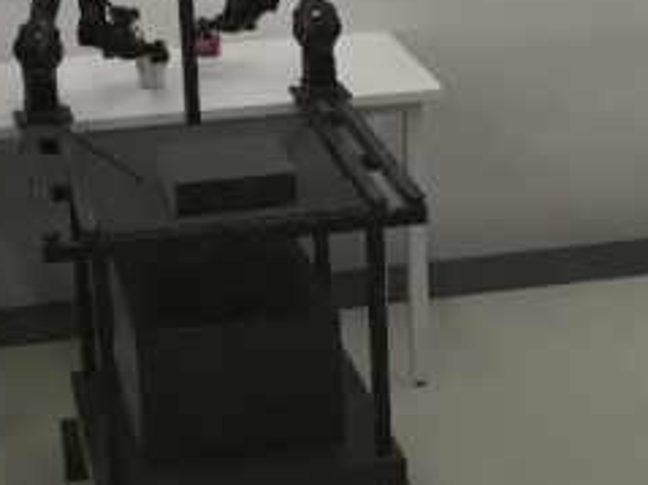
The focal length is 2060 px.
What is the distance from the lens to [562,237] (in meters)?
5.53

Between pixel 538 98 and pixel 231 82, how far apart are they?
981 mm

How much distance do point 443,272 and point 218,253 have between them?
1271mm

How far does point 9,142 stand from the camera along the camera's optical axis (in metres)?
4.58

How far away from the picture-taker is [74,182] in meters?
4.02

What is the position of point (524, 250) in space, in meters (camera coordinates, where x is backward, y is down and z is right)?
(-5.522, 0.022, 0.539)

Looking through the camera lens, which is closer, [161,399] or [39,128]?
[161,399]

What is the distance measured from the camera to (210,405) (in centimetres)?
399.5

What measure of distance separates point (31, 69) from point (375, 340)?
102.0cm

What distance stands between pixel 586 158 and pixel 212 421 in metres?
1.82

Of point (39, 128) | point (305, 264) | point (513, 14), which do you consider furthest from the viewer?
point (513, 14)

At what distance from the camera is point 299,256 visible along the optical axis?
4.30m

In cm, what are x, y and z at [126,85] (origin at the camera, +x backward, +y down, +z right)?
(-480.7, -36.6, -46.0)

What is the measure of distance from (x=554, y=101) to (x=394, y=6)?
51.4 cm

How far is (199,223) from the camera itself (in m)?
3.83

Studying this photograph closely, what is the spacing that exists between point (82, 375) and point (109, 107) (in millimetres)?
611

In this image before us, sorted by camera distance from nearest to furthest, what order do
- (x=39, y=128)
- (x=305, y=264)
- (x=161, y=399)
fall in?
(x=161, y=399) < (x=305, y=264) < (x=39, y=128)

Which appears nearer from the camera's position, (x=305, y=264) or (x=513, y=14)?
(x=305, y=264)

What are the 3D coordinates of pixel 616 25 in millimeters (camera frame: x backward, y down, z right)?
(-5368, -570, 770)

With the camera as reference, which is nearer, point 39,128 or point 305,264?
point 305,264

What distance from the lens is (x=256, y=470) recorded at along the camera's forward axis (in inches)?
156.99

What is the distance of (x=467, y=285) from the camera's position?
551.1 cm

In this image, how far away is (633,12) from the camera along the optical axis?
5.37 meters
